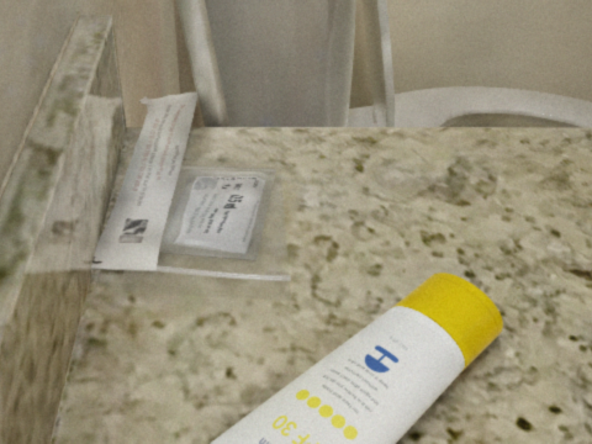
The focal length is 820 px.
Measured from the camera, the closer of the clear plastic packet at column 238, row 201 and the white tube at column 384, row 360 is the white tube.
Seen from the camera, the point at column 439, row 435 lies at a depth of 33.8 centimeters.
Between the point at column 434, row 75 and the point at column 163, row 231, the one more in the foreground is the point at column 163, row 231.
